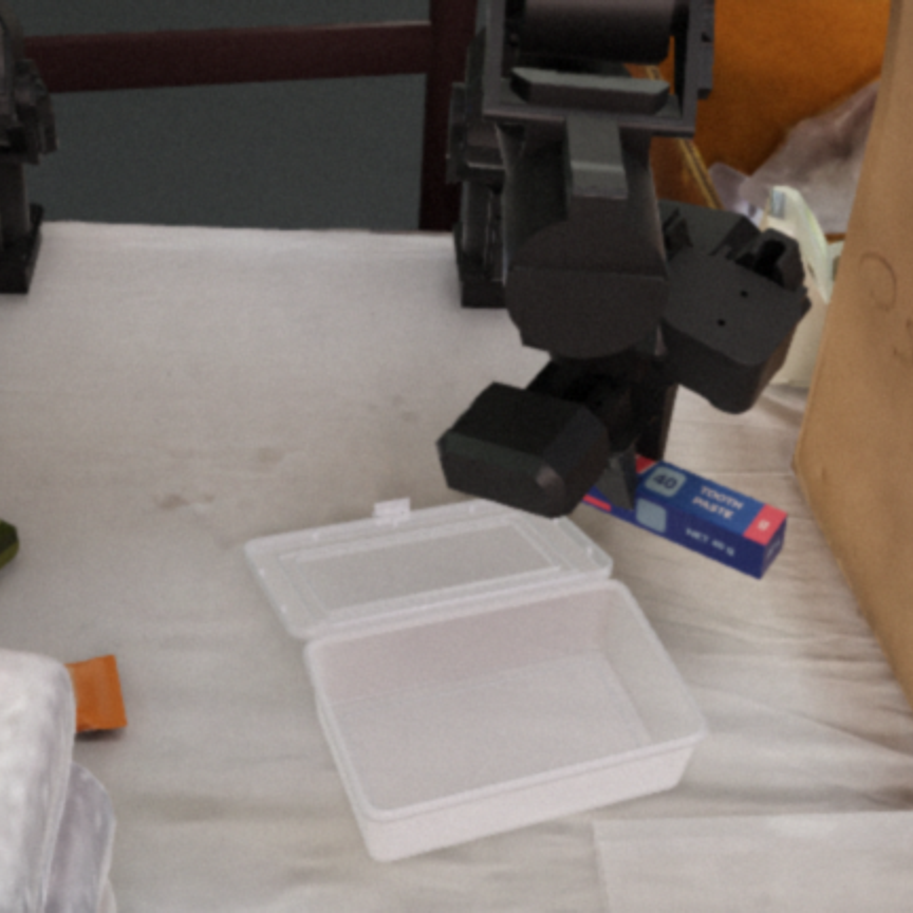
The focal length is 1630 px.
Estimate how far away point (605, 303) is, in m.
0.561
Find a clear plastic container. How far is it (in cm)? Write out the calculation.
Pixel: (478, 668)
Opposite edges: (317, 705), (642, 611)
Span in the image = sqrt((642 - 317)^2 + (705 - 611)^2) = 338 px
True span: about 15.7 cm
Distance = focal length * true span / span in the image = 1630 * 15.7 / 338 = 75.7 cm
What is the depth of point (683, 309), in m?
0.643
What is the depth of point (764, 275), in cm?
68.1
